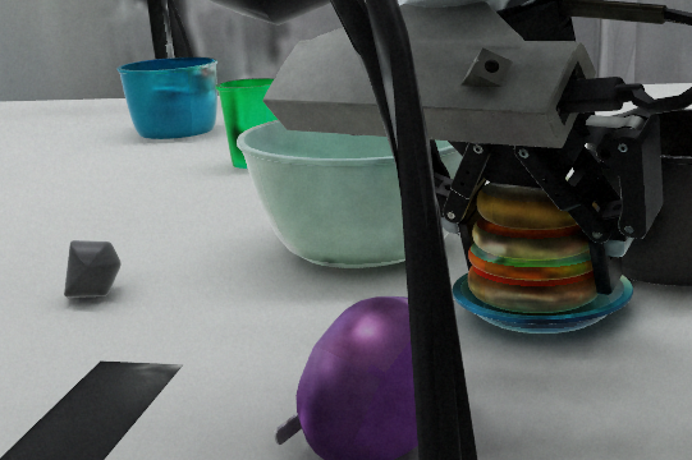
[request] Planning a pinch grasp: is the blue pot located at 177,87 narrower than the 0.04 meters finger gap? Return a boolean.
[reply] false
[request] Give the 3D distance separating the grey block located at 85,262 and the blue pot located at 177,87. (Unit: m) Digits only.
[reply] 0.492
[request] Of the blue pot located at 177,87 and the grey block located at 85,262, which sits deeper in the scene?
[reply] blue pot
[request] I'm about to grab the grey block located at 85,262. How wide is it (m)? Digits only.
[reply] 0.030
